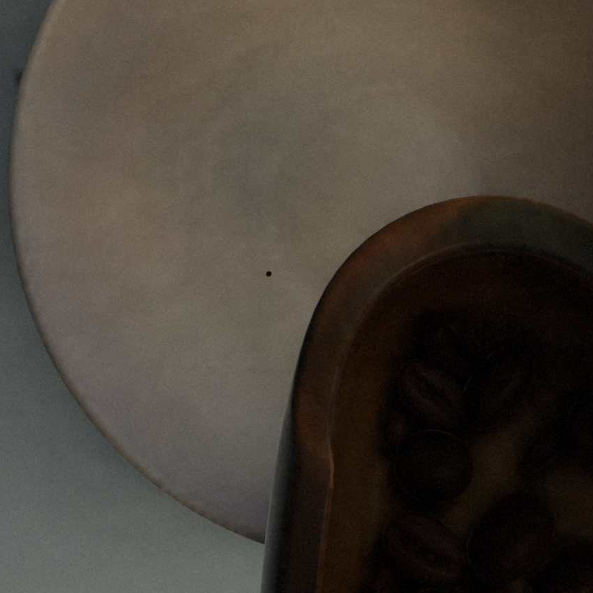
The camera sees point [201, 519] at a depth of 19.5 centimeters.
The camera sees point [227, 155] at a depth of 17.9 centimeters.
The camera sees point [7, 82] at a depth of 19.3 centimeters.
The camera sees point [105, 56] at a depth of 14.7 centimeters.
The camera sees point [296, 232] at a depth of 18.5 centimeters.
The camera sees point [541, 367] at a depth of 9.6 centimeters.
